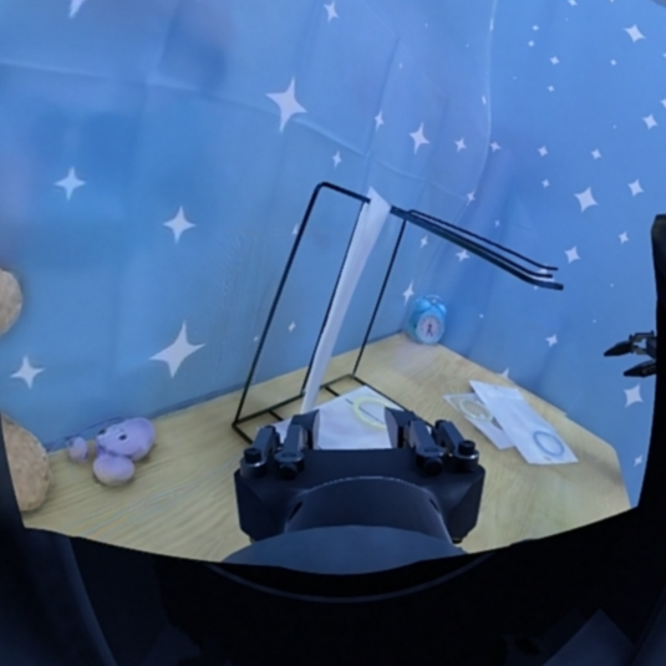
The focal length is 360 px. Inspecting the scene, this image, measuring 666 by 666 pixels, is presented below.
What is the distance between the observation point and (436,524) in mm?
78

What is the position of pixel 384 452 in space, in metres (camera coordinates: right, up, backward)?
(0.021, -0.048, -0.141)

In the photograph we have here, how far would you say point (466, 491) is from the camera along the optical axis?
108mm

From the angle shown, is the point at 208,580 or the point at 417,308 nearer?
the point at 208,580

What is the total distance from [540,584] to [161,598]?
0.063ft

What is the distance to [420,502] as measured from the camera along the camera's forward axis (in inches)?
3.40

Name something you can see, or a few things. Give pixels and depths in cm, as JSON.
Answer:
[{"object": "light blue alarm clock", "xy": [420, 328], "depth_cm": 87.2}, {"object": "small purple plush toy", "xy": [115, 440], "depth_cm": 28.6}, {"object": "black wire storage rack", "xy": [509, 269], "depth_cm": 21.8}, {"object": "white rectangular packet", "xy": [372, 218], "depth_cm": 23.4}]

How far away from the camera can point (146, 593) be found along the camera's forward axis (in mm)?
13

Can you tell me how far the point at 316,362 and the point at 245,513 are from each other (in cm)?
17.5

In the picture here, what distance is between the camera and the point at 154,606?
1.3cm

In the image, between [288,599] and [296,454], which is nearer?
[288,599]

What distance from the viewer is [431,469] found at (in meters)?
0.115

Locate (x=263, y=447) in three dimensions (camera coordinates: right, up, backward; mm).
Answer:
(-27, -44, -132)

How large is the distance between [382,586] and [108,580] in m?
0.014

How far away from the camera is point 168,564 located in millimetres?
13

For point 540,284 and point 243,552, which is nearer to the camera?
point 243,552

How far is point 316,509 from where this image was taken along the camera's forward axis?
0.084 meters
